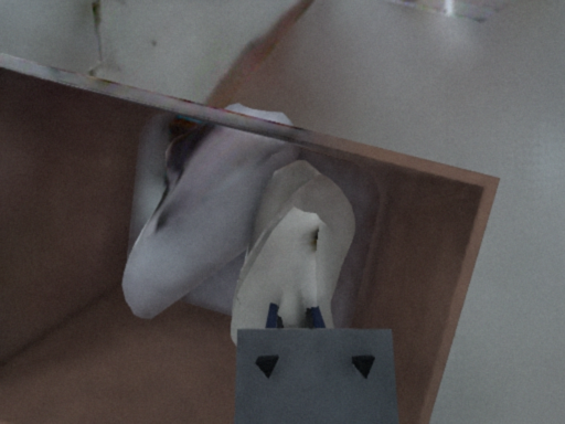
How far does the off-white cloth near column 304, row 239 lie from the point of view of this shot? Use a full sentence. The camera is separated from the off-white cloth near column 304, row 239 by 15.6 cm.
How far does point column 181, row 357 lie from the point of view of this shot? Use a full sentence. The camera is separated from point column 181, row 357 by 28.0 cm.
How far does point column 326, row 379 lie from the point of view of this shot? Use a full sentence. The camera is separated from point column 326, row 379 by 5.6 cm.
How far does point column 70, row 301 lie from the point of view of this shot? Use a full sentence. The camera is separated from point column 70, row 301 by 29.1 cm.
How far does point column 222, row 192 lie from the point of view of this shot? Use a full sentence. The camera is separated from point column 222, row 192 by 25.3 cm.
